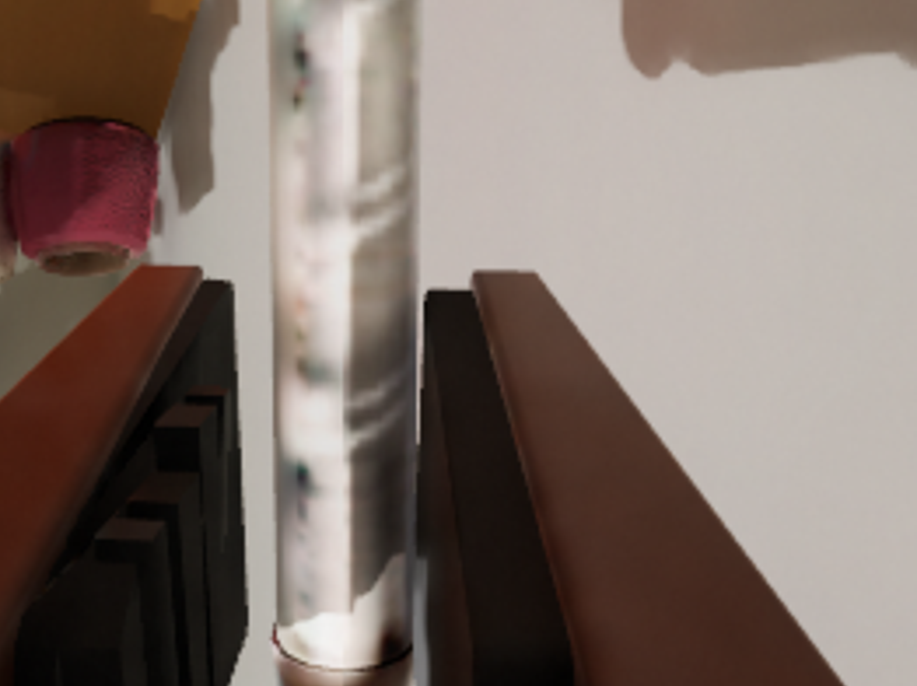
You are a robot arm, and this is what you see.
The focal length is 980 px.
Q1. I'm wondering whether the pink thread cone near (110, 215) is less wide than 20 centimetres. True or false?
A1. True

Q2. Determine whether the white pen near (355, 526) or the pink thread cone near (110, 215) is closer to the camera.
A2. The white pen

